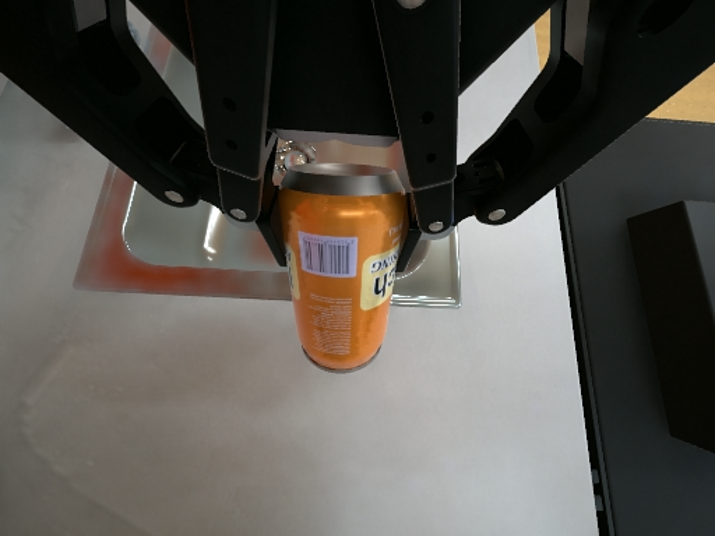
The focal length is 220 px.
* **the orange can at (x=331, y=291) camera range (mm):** 90
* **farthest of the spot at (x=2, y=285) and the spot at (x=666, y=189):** spot at (x=666, y=189)
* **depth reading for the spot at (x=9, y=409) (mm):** 178
